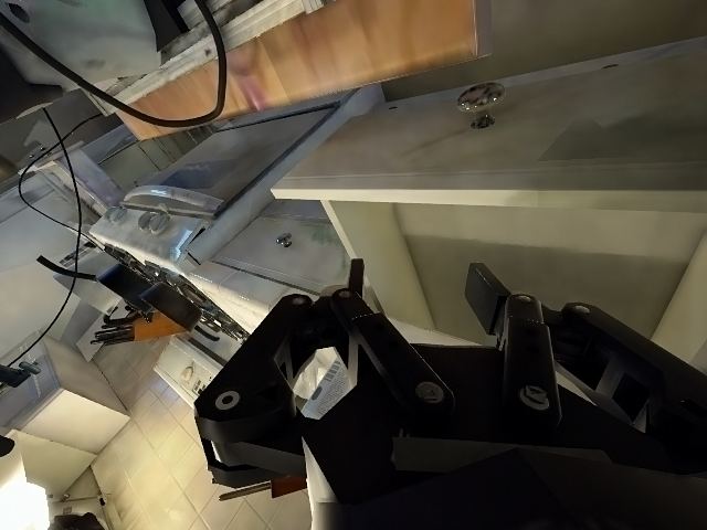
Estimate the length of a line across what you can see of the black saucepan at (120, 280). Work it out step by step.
True size ≈ 9.1 cm
Edges: (113, 292), (128, 267)
Size in pixels = √((128 - 113)² + (292 - 267)²) = 29 px
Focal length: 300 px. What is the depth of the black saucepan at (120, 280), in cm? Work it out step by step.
Depth = focal length × true size / size in pixels = 300 × 9.1 / 29 = 94.1 cm
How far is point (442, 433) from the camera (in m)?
0.067
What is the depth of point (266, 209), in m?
0.723
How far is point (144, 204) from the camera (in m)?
0.951
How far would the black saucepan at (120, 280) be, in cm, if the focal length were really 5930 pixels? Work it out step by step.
Depth = focal length × true size / size in pixels = 5930 × 9.1 / 29 = 1860.8 cm
